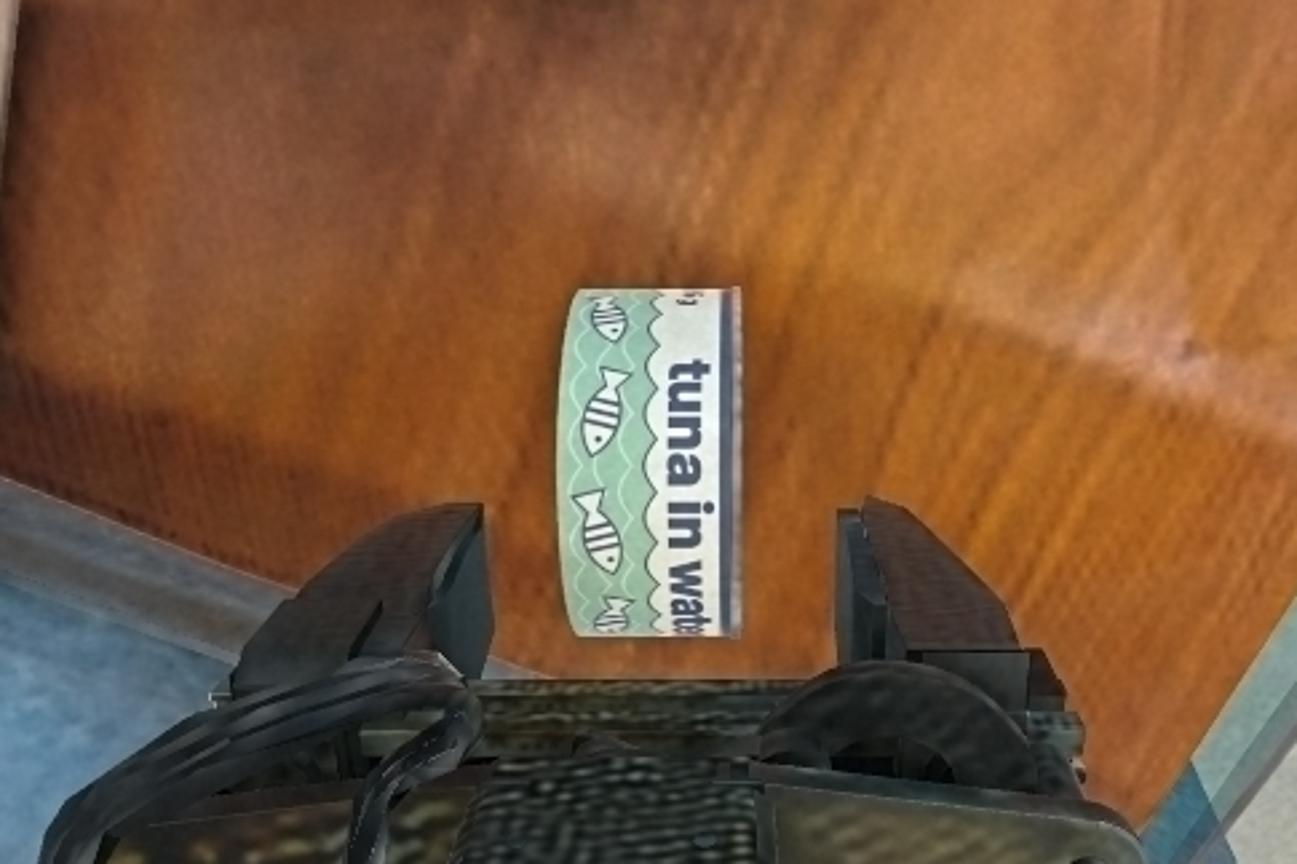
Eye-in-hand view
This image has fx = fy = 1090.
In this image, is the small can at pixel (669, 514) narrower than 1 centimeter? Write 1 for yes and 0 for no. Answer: 0
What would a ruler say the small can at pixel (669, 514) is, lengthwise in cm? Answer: It's 6.0 centimeters long.
